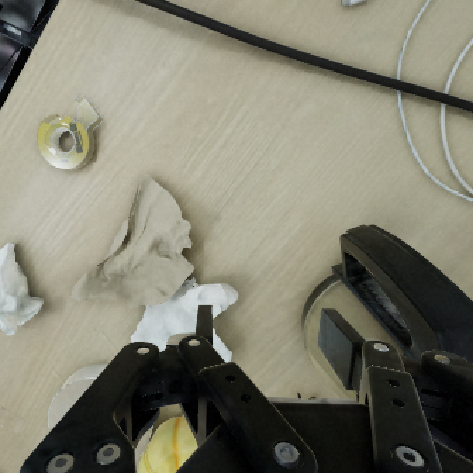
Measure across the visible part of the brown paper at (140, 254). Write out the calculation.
Real size: about 8.8 cm
Edge pixels: (115, 239), (183, 281)
Apparent size = sqrt((183 - 115)^2 + (281 - 239)^2) = 80 px
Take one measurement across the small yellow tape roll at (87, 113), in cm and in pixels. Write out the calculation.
Real size: about 7.6 cm
Edge pixels: (42, 157), (101, 114)
Apparent size = sqrt((101 - 42)^2 + (157 - 114)^2) = 73 px
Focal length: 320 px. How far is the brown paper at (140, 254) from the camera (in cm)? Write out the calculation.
Distance from the camera = focal length * real size / apparent size = 320 * 8.8 / 80 = 35.2 cm
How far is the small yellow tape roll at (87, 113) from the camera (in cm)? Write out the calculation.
Distance from the camera = focal length * real size / apparent size = 320 * 7.6 / 73 = 33.3 cm
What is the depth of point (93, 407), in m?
0.085
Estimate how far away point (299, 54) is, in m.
0.299
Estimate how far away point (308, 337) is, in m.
0.330
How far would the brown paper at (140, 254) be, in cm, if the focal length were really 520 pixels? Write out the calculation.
Distance from the camera = focal length * real size / apparent size = 520 * 8.8 / 80 = 57.2 cm
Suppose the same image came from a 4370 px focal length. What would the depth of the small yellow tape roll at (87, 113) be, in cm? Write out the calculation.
Distance from the camera = focal length * real size / apparent size = 4370 * 7.6 / 73 = 455.0 cm
